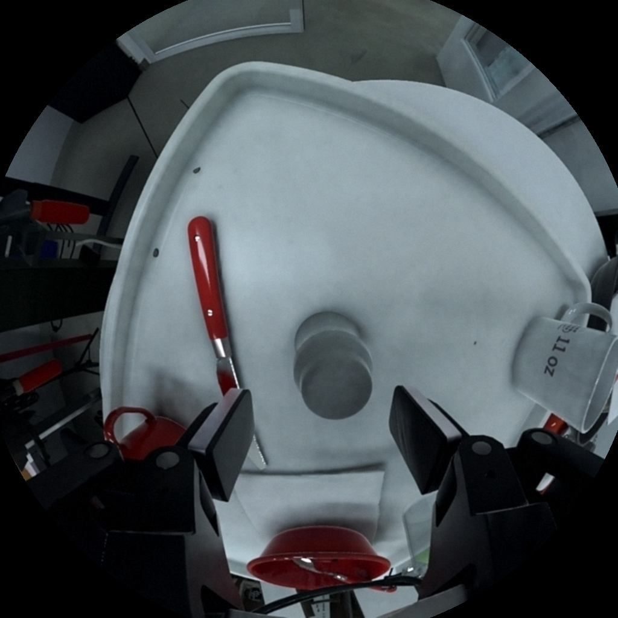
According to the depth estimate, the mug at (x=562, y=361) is nine centimetres from the camera.
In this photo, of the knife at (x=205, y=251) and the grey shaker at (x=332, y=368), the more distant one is the knife.
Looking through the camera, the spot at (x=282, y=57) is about seventy-one centimetres away.
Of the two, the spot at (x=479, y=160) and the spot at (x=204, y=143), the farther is the spot at (x=204, y=143).
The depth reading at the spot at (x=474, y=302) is fifteen centimetres.
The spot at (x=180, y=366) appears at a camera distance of sixteen centimetres.
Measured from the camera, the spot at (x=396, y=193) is fourteen centimetres away.
